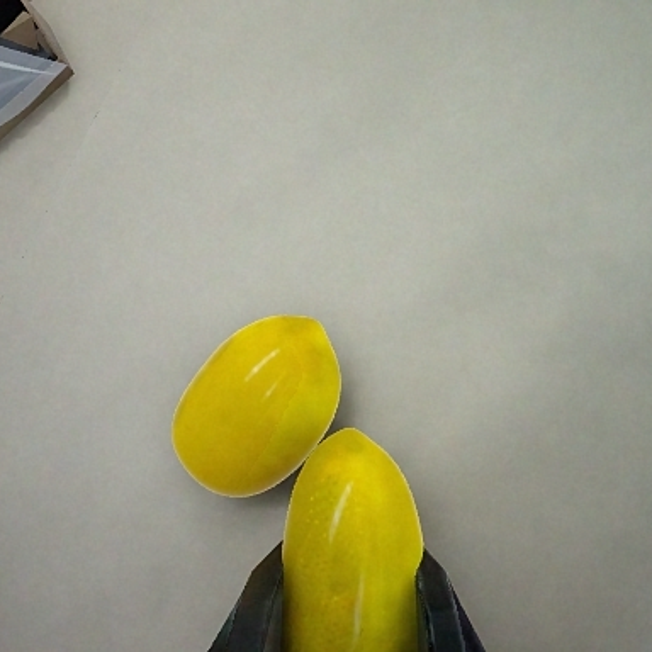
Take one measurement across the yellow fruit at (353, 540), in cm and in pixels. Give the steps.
Real size ≈ 3.7 cm
Endpoints: (283, 539), (422, 541)
Apparent size = √((422 - 283)² + (541 - 539)²) = 139 px
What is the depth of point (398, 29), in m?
0.241
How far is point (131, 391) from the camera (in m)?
0.184
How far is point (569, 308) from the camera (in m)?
0.162
